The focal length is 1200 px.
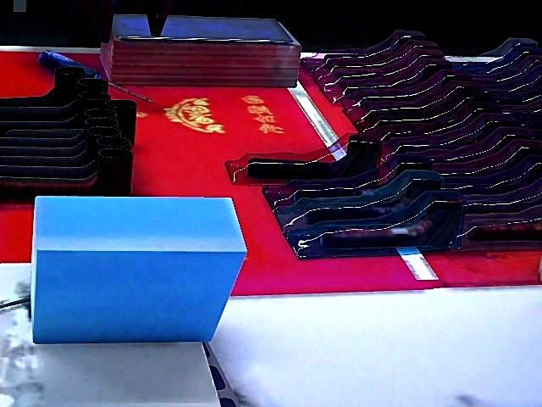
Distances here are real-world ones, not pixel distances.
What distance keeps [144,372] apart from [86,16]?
104.4 centimetres

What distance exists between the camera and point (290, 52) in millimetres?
1463

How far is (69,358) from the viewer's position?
851 millimetres

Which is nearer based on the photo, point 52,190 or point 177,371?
point 177,371

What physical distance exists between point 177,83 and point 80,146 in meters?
0.273

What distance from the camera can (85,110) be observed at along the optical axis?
4.100ft

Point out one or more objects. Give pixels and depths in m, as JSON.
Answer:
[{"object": "blue box", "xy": [150, 262], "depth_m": 0.831}]

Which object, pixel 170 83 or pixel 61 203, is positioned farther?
pixel 170 83

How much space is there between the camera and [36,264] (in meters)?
0.817

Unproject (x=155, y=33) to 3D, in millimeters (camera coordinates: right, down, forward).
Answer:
(-131, -192, 1355)

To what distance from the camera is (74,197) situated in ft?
2.907

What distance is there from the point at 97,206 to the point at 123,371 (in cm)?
12.4

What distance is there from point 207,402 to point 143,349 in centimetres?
7.7

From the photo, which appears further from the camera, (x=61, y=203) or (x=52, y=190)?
(x=52, y=190)

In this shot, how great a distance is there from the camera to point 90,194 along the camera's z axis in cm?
113.0

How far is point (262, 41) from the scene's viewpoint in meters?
1.461

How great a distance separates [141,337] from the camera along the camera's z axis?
0.874m

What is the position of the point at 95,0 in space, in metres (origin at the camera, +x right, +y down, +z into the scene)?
(-0.193, -0.223, 1.314)
